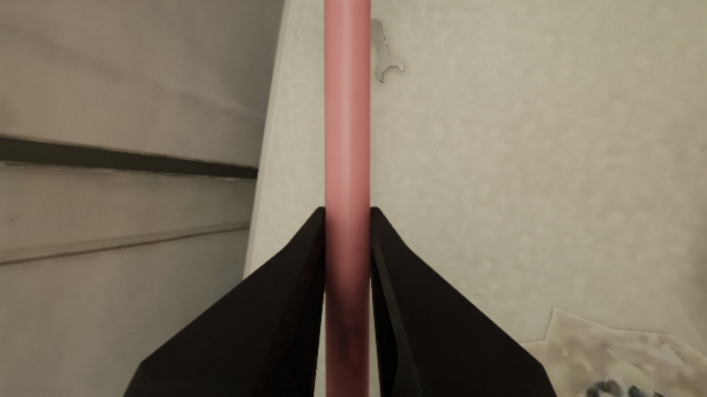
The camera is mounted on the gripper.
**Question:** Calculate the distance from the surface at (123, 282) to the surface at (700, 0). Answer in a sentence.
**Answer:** I get 0.518 m.

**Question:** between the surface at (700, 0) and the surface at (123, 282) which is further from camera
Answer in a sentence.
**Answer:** My answer is the surface at (123, 282).

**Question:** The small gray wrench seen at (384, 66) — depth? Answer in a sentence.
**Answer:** Its depth is about 0.252 m.

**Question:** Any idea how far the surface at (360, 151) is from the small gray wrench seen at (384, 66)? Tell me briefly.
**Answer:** 0.174 m or so.

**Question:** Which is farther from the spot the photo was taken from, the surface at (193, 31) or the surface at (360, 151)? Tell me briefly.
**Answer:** The surface at (193, 31), by depth.

